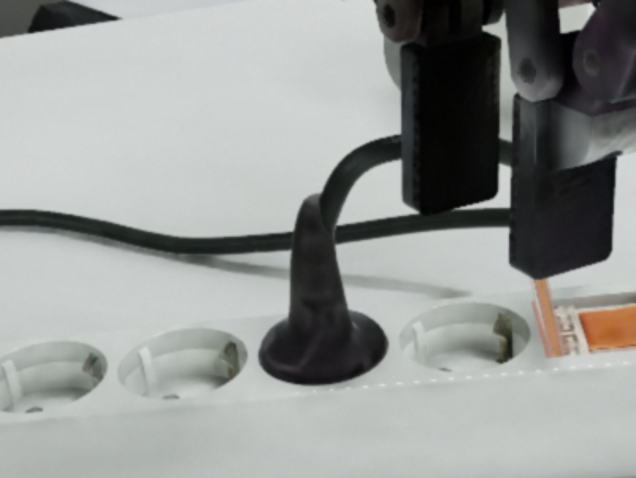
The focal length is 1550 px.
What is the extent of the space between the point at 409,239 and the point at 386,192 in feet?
0.141

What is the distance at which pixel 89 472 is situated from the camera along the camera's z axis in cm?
45.0

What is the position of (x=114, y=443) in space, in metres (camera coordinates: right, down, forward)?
(-0.058, 0.059, 0.445)

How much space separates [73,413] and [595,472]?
15.2 centimetres

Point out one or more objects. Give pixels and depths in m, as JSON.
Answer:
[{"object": "white power strip", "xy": [37, 443], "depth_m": 0.445}]

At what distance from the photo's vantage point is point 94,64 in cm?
80.5

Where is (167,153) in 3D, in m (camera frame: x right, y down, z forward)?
(-0.068, -0.038, 0.696)

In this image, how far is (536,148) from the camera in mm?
297

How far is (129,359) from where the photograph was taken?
1.542 ft

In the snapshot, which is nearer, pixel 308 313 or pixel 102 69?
pixel 308 313

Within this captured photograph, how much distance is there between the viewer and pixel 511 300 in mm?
472

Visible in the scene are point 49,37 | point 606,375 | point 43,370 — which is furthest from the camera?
point 49,37

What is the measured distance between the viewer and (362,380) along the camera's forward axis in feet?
1.449

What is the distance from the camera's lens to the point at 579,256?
313mm

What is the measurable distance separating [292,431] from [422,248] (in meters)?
0.164

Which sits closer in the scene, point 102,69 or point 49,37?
point 102,69

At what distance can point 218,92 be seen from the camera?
75.4cm

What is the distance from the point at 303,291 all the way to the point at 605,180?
0.149m
